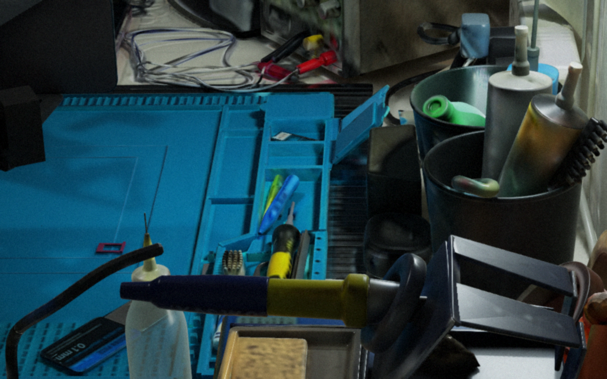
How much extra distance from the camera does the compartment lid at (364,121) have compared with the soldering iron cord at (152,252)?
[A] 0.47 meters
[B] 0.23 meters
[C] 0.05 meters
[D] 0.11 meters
[A]

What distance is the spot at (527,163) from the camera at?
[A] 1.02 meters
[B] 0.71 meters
[A]

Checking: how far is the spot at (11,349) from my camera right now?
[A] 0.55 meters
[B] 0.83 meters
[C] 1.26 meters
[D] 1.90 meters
[B]

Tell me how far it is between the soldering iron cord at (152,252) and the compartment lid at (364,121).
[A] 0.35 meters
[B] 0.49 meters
[B]

